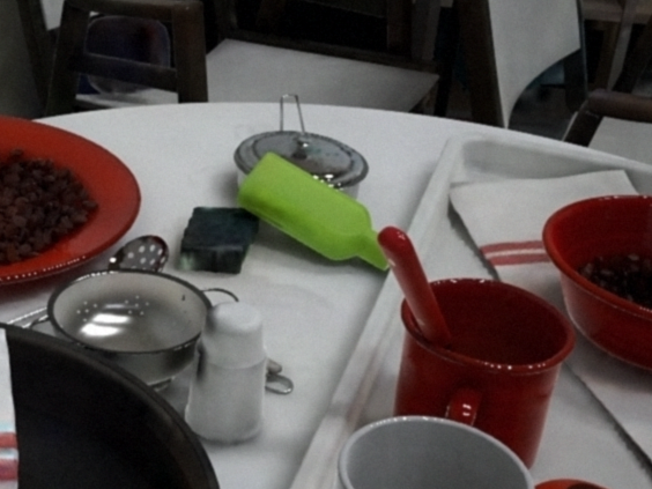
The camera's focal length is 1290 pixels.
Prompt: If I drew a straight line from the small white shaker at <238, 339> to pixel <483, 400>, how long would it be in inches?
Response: 5.1in

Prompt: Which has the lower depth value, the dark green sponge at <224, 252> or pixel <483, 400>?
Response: pixel <483, 400>

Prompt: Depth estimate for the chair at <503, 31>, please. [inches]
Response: 71.1in

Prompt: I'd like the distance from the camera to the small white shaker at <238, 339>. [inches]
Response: 26.6in

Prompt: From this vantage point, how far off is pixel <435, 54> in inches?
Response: 98.7in

